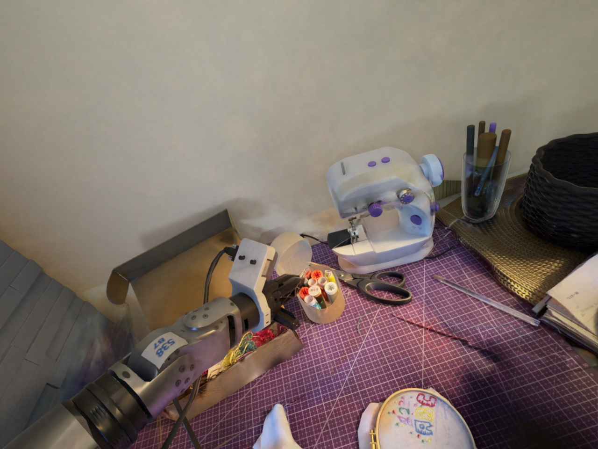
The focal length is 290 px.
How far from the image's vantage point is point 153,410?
241mm

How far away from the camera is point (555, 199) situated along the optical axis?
1.349 feet

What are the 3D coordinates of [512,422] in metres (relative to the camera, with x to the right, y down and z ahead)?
(0.233, 0.216, 0.313)

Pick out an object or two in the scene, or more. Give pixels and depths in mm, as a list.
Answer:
- black handled scissors (360, 285): 482 mm
- white mini sewing machine (372, 242): 488 mm
- clear pen (518, 314): 382 mm
- pens (486, 146): 441 mm

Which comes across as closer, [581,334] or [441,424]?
[441,424]

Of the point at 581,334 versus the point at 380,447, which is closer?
the point at 380,447

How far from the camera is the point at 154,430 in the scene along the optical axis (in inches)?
16.40

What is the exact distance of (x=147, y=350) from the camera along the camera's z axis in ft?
0.858

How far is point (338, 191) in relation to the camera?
0.410m

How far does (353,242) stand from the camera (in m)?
0.489

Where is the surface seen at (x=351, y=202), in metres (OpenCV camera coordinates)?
(0.074, -0.031, 0.403)

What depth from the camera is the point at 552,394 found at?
0.320 meters

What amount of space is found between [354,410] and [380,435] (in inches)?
1.87

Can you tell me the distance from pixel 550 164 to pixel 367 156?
0.326 metres

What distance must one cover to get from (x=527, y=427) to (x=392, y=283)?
0.721 ft

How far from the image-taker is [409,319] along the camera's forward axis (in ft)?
1.408

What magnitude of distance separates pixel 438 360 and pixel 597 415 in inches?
5.92
